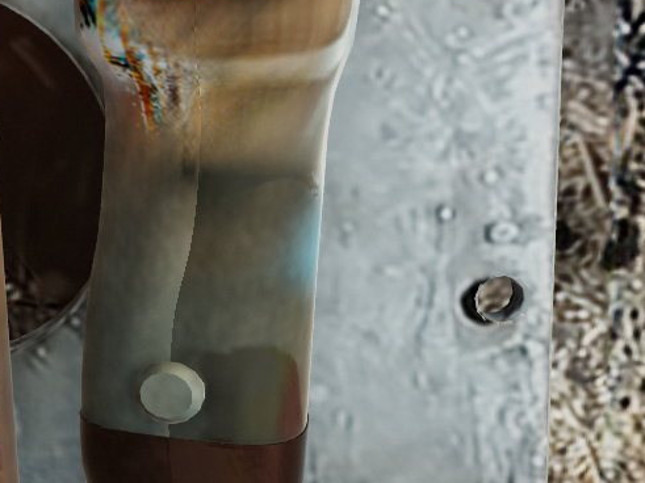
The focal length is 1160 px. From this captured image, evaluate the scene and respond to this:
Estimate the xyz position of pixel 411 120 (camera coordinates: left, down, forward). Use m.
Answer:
(-0.026, -0.035, 0.341)

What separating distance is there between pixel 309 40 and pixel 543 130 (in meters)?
0.104

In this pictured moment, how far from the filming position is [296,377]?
303 mm

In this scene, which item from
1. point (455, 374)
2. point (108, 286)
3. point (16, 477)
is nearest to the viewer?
point (108, 286)

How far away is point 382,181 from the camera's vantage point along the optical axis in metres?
0.344

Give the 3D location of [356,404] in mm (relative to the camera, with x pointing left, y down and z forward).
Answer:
(-10, 50, 355)

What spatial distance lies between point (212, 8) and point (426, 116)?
0.318 ft

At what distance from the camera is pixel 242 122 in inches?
10.88

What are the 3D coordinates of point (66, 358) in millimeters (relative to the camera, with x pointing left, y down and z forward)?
(78, 36, 349)

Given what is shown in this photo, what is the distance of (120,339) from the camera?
0.284 meters

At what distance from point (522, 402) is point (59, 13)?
18.1 centimetres

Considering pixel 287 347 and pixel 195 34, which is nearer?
pixel 195 34

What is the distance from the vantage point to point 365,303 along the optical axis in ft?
1.147

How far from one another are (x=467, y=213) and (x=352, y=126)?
0.043m

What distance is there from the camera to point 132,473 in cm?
29.2

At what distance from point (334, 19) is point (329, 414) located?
136mm

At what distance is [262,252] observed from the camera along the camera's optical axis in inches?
11.22

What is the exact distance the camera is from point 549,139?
1.130 ft

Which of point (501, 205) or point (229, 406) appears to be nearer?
point (229, 406)

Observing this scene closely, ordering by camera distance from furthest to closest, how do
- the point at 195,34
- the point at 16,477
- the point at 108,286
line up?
the point at 16,477
the point at 108,286
the point at 195,34

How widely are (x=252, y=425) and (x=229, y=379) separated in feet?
0.050

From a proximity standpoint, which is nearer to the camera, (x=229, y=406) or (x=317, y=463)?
(x=229, y=406)

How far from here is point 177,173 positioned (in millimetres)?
279
